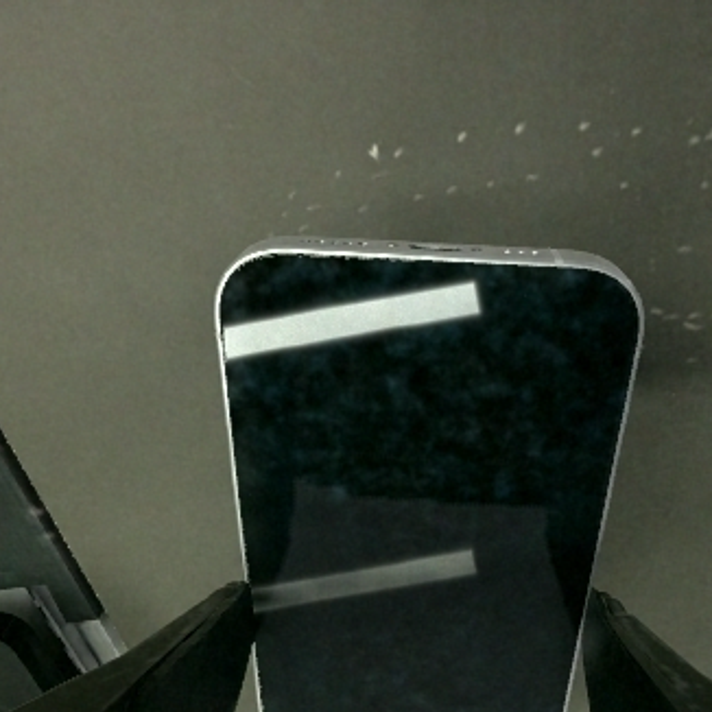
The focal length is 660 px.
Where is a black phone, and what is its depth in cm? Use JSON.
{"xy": [437, 370], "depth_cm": 11.2}
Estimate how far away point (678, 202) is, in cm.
16.9
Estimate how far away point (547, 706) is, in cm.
15.1
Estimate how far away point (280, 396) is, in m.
0.114
